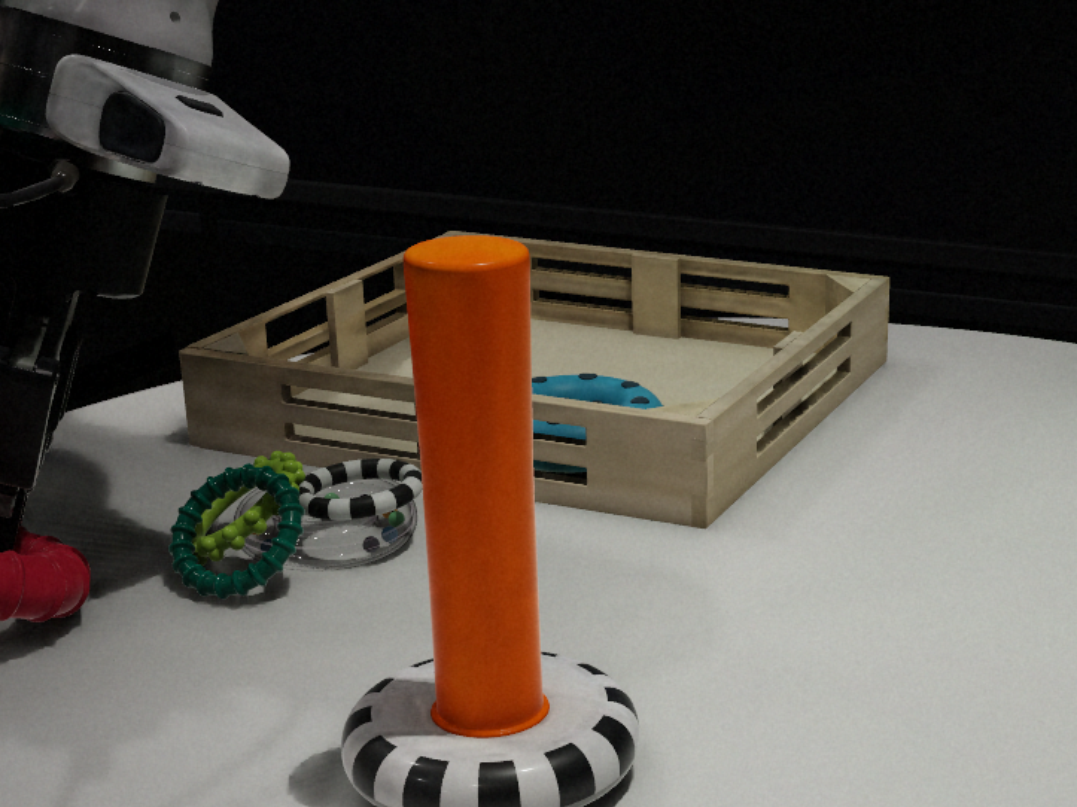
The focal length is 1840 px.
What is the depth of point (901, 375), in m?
1.090
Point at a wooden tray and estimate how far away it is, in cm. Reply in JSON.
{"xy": [712, 450], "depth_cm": 86.5}
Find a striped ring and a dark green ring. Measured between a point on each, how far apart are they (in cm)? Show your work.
Striped ring: pixel (349, 468), depth ≈ 86.5 cm
Dark green ring: pixel (243, 475), depth ≈ 81.4 cm
Gap across the image ≈ 3.7 cm
Depth gap = 86.5 − 81.4 = 5.1 cm
Distance = √(gap across the image² + depth gap²) = √(3.7² + 5.1²) = 6.3 cm
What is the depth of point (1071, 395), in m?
1.057
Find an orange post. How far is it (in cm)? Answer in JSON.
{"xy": [550, 742], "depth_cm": 63.0}
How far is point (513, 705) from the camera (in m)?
0.638
